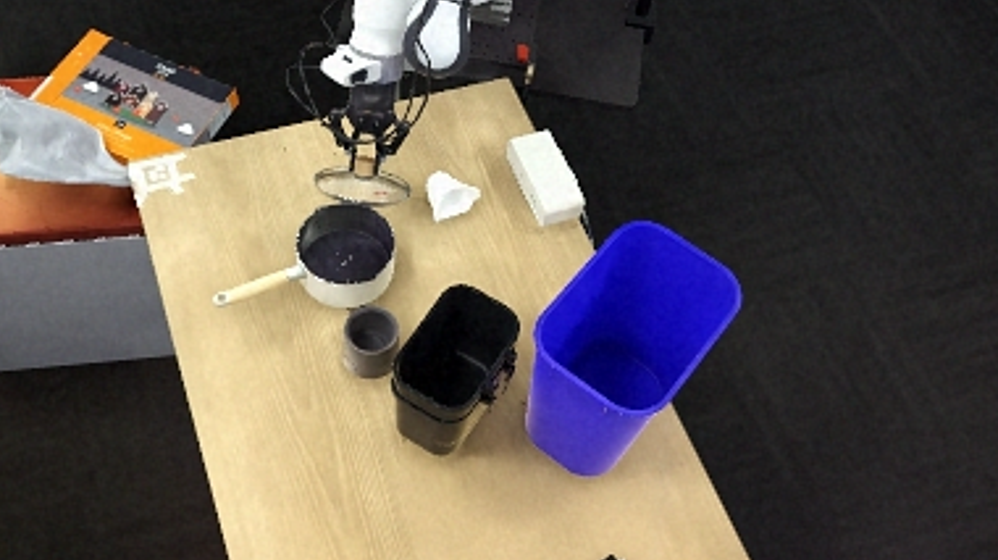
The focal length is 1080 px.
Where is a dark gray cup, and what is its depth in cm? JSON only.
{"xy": [368, 335], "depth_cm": 175.5}
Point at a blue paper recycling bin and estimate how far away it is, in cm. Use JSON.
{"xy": [634, 345], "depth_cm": 176.1}
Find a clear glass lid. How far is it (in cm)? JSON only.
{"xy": [340, 180], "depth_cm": 181.3}
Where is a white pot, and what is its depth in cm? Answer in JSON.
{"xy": [334, 264], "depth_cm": 183.3}
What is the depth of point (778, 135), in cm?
304.3
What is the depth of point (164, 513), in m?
2.352
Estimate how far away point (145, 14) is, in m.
3.119
